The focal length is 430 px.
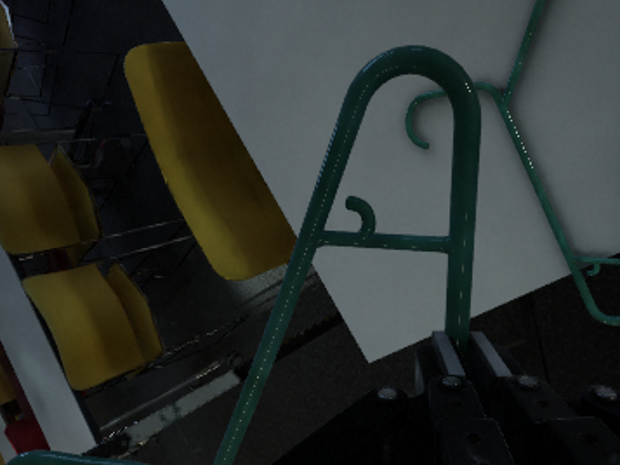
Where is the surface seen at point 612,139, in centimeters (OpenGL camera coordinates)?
(26.3, 8.0, -34.9)

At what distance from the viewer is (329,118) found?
563 millimetres

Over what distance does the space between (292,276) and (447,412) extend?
0.262ft

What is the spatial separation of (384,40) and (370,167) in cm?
14.3

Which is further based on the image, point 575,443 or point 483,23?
point 483,23

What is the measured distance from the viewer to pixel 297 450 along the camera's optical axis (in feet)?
0.299

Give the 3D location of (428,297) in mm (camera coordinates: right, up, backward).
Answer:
(148, -82, -516)

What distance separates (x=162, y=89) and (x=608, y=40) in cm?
74.6

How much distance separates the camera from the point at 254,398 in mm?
184

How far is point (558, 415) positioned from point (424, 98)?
41.1cm

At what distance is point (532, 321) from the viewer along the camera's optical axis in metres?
0.997

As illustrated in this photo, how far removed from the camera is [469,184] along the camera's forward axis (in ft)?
0.436

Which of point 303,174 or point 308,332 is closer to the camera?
point 303,174

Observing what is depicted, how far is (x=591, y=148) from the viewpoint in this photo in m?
0.361

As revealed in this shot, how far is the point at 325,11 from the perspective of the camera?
0.531 meters

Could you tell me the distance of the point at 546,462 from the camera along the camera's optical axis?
0.282ft

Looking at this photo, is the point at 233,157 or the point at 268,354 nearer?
the point at 268,354
